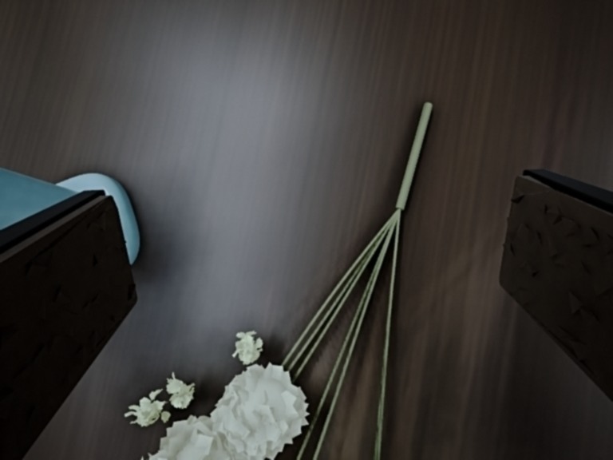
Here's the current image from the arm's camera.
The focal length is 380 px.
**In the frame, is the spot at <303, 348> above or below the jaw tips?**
below

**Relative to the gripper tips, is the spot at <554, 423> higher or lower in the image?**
lower

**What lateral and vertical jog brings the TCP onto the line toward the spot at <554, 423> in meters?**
0.144 m right; 0.156 m down

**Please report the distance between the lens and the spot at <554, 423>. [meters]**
0.224 m

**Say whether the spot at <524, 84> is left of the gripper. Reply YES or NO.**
NO

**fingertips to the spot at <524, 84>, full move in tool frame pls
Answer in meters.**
0.141 m right; 0.028 m up; 0.188 m forward

